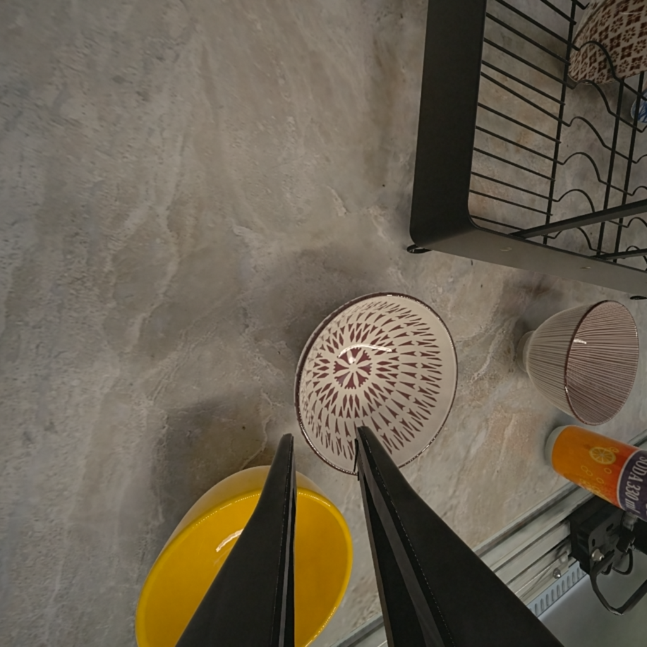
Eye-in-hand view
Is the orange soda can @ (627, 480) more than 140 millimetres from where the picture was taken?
Yes.

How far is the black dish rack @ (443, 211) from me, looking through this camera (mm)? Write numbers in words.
One hundred fifty-three millimetres.

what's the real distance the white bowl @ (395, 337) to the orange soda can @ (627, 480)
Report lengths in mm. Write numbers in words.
Two hundred seventy-four millimetres.

